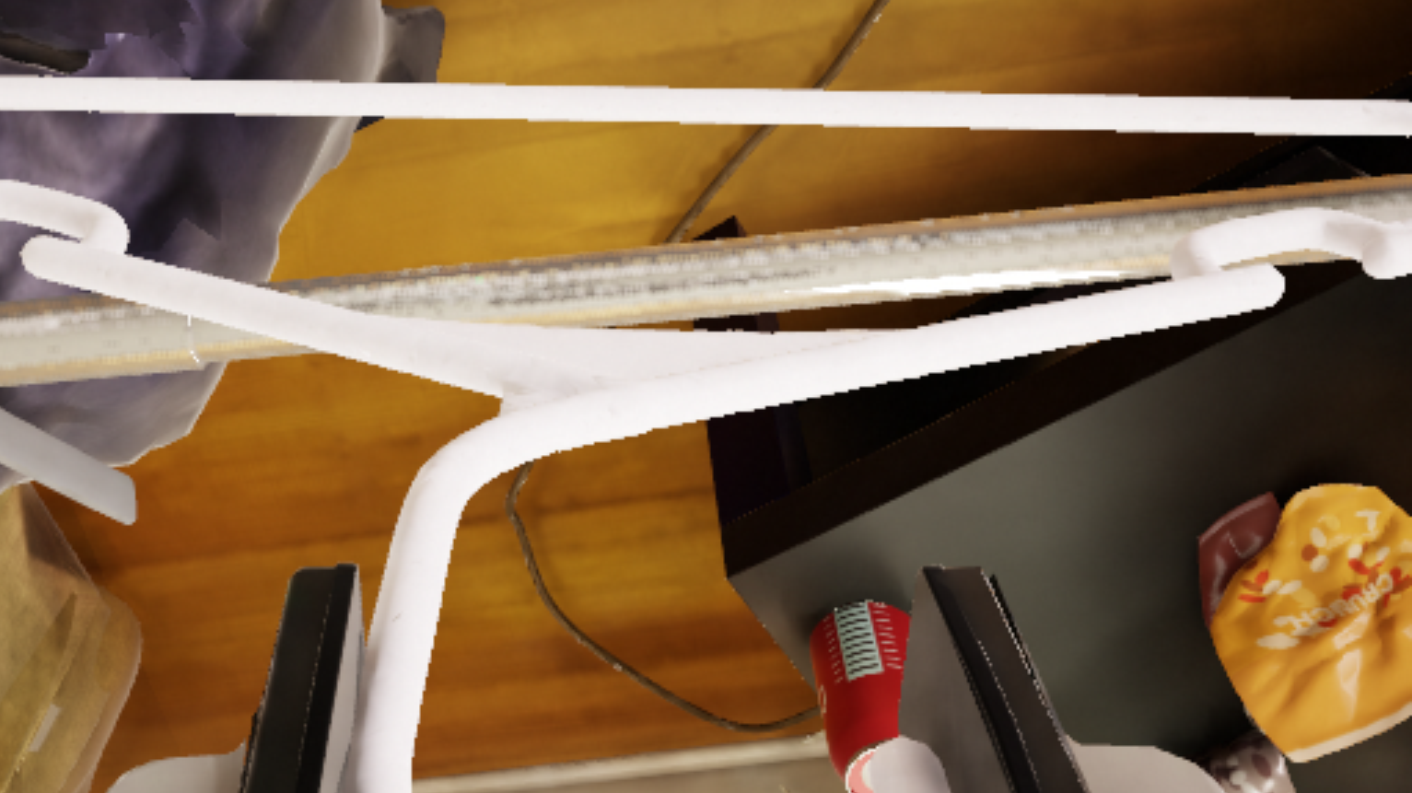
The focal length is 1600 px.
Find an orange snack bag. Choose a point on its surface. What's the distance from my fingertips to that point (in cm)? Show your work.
Where the fingertips would meet: at (630, 626), depth ≈ 16.8 cm
Orange snack bag: at (1313, 612), depth ≈ 90.1 cm
Ahead = object depth − fingertip depth = 90.1 − 16.8 = 73.3 cm
Right of the fingertips ≈ 43.1 cm
Down from the fingertips ≈ 6.5 cm
Distance = √(ahead² + right² + down²) = √(73.3² + 43.1² + 6.5²) = 85.3 cm
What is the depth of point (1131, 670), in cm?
100.0
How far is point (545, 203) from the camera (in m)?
1.30
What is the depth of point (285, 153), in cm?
75.6
